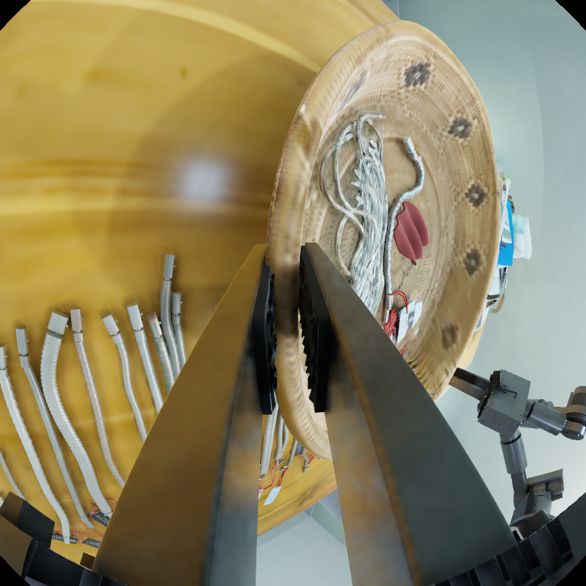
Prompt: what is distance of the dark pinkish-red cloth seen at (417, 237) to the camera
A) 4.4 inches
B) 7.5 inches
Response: B

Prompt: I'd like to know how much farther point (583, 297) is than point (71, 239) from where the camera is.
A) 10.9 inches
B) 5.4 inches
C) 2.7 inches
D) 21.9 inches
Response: D

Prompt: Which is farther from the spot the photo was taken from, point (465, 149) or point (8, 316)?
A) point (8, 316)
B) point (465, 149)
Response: B

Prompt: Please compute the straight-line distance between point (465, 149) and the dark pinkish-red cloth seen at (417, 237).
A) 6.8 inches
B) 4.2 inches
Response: B

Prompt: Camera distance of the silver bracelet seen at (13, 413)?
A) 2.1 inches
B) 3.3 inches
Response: B

